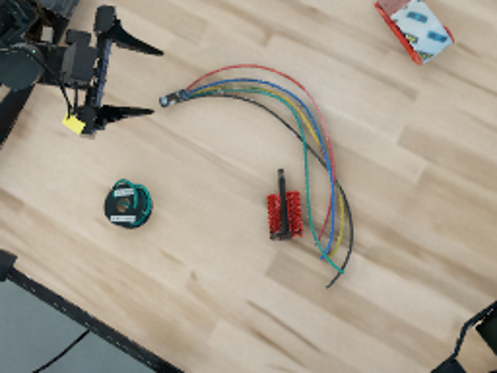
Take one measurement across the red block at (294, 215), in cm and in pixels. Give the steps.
True size ≈ 6.7 cm
Edges: (292, 192), (296, 236)
Size in pixels = √((296 − 292)² + (236 − 192)²) = 44 px
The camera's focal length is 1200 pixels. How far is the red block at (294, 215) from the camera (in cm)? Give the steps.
Depth = focal length × true size / size in pixels = 1200 × 6.7 / 44 = 182.7 cm
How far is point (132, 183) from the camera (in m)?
1.850
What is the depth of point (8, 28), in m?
1.638
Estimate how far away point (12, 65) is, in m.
1.562
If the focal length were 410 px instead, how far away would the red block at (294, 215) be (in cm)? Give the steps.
Depth = focal length × true size / size in pixels = 410 × 6.7 / 44 = 62.4 cm
